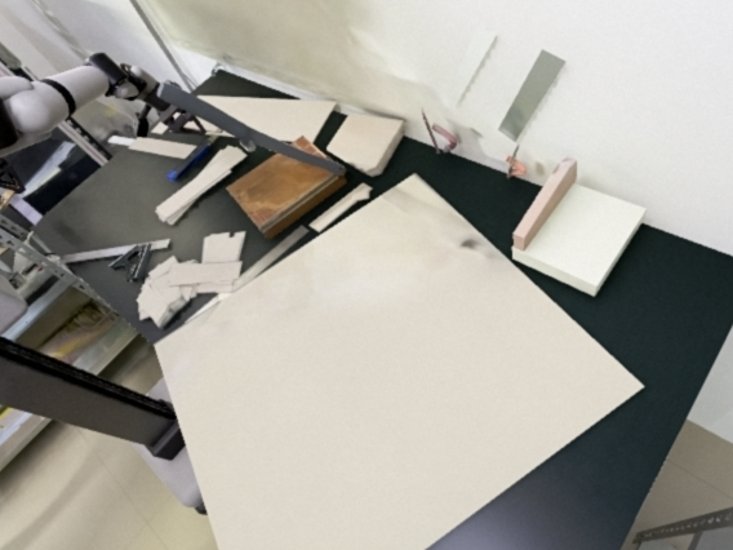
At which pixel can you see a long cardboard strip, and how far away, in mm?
(182, 195), 1186 mm

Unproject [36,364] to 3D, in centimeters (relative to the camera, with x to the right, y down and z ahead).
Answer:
(-74.9, 21.7, 113.9)

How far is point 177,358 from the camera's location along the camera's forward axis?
3.054ft

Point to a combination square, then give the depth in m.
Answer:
[133,271], 1.092 m

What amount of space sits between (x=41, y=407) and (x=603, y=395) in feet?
4.196

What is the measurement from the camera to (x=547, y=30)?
0.657m

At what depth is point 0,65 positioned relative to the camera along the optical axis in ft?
5.525

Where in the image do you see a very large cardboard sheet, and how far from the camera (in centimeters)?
[462,391], 69.9 centimeters

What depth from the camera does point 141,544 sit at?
5.332 feet

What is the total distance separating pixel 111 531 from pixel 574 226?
1.886 m

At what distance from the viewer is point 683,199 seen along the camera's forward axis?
0.695 metres

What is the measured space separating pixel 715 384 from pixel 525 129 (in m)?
0.832

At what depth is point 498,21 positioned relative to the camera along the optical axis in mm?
707

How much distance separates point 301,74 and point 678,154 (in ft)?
3.180

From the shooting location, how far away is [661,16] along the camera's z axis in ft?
1.743

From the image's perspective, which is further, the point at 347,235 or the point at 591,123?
the point at 347,235

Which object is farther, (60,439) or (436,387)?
(60,439)

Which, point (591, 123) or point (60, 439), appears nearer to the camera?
point (591, 123)

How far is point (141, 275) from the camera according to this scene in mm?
1089

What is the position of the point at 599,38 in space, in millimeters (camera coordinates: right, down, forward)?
(343, -337, 608)
